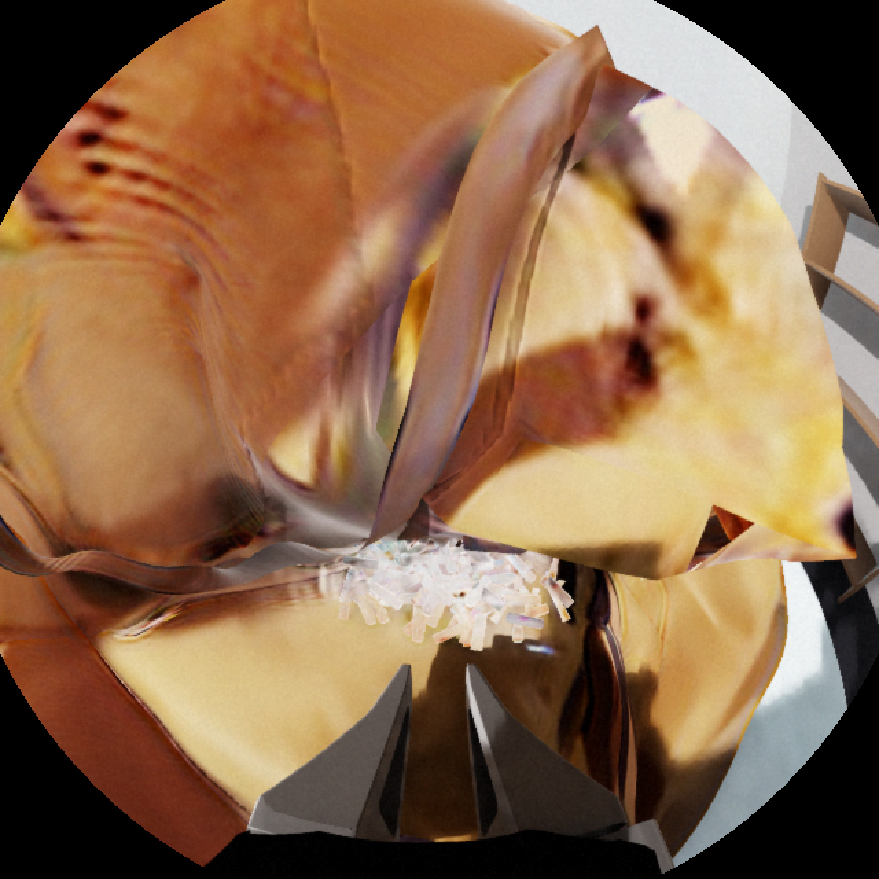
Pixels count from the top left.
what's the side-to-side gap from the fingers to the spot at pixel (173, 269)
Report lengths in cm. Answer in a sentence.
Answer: The left/right gap between the gripper fingers and the spot at pixel (173, 269) measures 10 cm left.
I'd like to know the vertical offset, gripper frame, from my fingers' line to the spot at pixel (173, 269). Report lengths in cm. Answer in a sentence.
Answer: Relative to where the jaws point in the wrist view, the spot at pixel (173, 269) is 15 cm up.
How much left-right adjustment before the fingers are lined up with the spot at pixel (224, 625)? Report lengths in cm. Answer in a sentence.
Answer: I need to move sideways to line up with the spot at pixel (224, 625), and the move is 10 cm left.
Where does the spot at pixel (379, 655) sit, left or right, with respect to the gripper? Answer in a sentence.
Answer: Relative to the end effector, the spot at pixel (379, 655) falls on the left.
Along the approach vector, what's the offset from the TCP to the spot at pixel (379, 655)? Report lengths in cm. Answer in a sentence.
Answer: In the gripper's forward direction, the gap from the tips to the spot at pixel (379, 655) measures 2 cm.
